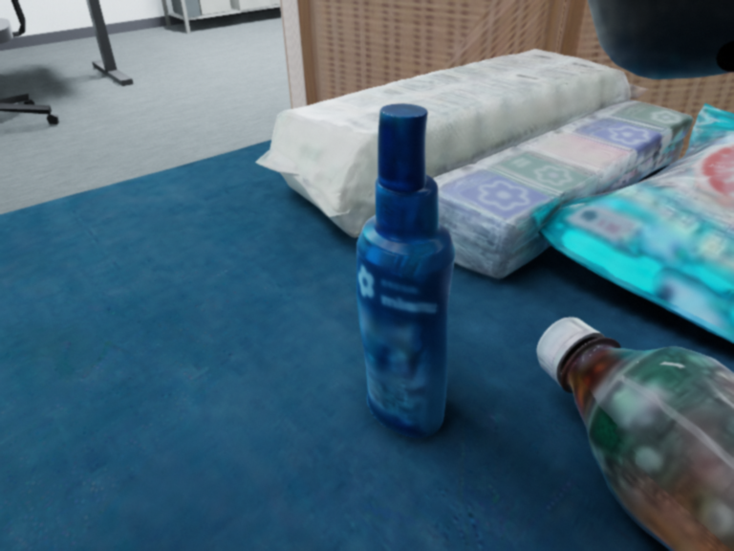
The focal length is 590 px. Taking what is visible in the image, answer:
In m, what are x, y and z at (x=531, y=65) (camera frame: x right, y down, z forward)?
(0.149, -0.190, 0.531)

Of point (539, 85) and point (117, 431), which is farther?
point (539, 85)

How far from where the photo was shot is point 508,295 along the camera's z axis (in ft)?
1.200

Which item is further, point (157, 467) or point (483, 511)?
point (157, 467)

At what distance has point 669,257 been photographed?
0.332 meters

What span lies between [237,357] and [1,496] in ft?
0.404

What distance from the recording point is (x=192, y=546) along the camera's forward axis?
0.232 metres

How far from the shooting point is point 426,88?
0.478 metres

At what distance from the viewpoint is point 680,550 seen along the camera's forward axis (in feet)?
0.664

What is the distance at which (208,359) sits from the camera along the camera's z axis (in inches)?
12.78

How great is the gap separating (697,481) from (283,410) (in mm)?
179

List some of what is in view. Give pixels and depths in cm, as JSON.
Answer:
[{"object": "blue spray bottle", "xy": [411, 387], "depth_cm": 25.4}]

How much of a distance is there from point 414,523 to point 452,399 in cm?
7.2

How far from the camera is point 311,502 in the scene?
0.247m

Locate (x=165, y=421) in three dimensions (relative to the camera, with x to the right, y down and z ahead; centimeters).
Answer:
(-9.9, 7.2, 28.7)

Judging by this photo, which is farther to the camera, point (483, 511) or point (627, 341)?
point (627, 341)

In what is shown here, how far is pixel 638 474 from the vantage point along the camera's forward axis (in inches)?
8.25

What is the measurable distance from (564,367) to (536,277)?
129mm
